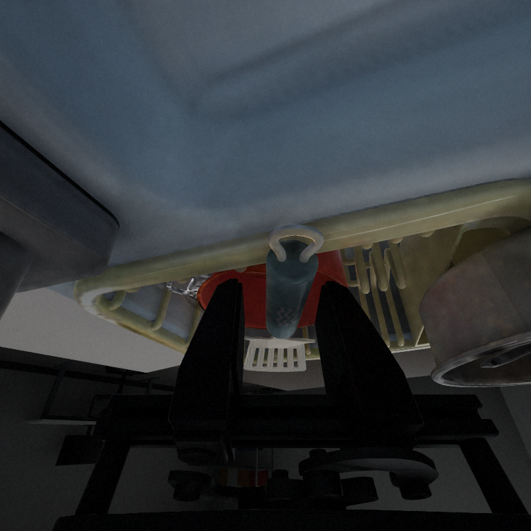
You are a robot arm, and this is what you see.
Give the depth of the point at (198,314) relative to the camera.
roughly 18.6 cm
Is the point at (235,19) less than 22 cm away from the gripper tips or not? Reply YES or NO.
YES
Which direction, left or right, aligns the end effector with the point at (148,70)?
left
For the next grasp on the point at (198,314), shift left or shift right?
left
Would the hand remain short of the point at (148,70) following a 5 cm forward move along its axis? Reply YES or NO.
NO
